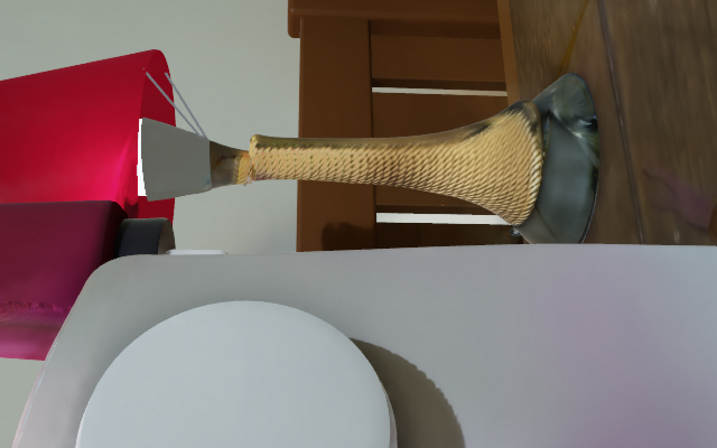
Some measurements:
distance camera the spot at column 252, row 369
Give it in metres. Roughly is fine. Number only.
0.16
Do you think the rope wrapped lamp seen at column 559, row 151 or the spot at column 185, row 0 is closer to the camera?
rope wrapped lamp seen at column 559, row 151
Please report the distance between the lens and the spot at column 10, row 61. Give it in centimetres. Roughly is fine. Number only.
144
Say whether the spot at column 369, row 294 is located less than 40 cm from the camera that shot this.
Yes
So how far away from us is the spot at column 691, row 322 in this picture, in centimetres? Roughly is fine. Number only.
21
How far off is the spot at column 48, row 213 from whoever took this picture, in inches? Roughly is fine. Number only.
9
